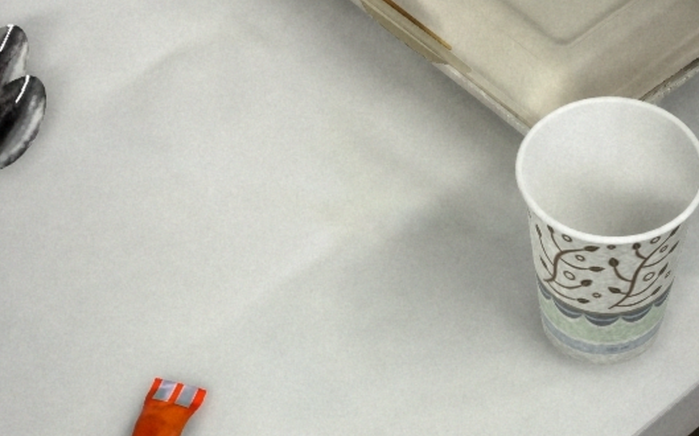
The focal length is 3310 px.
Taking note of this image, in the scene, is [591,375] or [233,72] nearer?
[591,375]

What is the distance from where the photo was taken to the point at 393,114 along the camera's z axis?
1713mm

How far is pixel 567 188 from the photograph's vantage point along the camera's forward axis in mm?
1595

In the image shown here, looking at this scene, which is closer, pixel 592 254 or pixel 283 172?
pixel 592 254

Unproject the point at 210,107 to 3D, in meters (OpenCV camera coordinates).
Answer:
(-0.072, -0.057, 1.718)

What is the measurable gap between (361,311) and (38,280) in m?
0.161

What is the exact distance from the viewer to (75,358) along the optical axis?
161.2cm

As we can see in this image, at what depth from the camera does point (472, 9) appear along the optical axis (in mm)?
1665

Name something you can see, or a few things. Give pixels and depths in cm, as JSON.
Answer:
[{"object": "paper cup", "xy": [619, 161], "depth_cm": 158.9}, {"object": "metal utensil", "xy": [13, 135], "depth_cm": 170.1}]

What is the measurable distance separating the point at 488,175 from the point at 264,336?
0.152 meters

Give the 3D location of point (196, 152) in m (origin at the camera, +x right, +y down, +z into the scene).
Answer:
(-0.079, -0.034, 1.698)

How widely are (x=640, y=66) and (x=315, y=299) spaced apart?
7.90 inches

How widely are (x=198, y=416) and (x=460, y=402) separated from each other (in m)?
0.126

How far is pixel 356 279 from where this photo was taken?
1.642 m

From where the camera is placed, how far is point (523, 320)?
162.4 cm

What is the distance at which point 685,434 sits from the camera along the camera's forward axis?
5.315 feet

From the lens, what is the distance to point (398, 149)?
1.697m
